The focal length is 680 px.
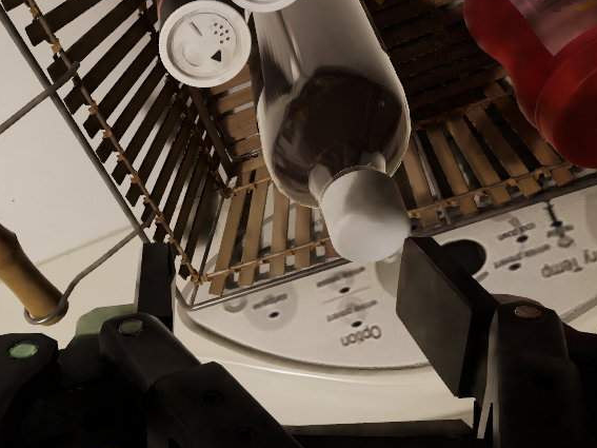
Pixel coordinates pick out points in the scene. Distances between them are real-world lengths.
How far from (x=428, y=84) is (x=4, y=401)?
1.251ft

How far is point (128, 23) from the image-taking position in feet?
1.27

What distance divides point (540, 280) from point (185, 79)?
241 mm

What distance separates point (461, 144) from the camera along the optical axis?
1.392ft

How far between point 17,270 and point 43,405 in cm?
22.1

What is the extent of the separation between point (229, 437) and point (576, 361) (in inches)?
2.85

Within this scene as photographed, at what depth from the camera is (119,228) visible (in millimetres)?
483

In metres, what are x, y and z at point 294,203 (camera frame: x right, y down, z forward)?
(-0.004, -0.013, 0.460)

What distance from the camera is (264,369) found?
1.416ft

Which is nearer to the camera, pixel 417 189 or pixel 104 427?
pixel 104 427

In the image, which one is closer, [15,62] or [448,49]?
[15,62]

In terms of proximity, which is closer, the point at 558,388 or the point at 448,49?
the point at 558,388

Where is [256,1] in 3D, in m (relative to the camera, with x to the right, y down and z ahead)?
(-0.019, -0.094, 0.292)

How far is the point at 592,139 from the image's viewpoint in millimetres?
328

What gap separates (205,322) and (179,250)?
0.07 m

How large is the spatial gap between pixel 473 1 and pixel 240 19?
0.16 metres

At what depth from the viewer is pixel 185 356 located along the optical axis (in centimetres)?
10.8

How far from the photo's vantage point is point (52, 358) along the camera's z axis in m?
0.11

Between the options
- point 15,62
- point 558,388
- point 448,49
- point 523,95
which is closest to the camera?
point 558,388

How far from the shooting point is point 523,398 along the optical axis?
99 millimetres

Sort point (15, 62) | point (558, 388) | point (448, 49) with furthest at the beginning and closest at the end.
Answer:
point (448, 49)
point (15, 62)
point (558, 388)

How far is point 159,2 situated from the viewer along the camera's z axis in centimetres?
31.1

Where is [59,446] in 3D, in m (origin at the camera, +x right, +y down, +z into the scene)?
(-0.041, 0.038, 0.110)
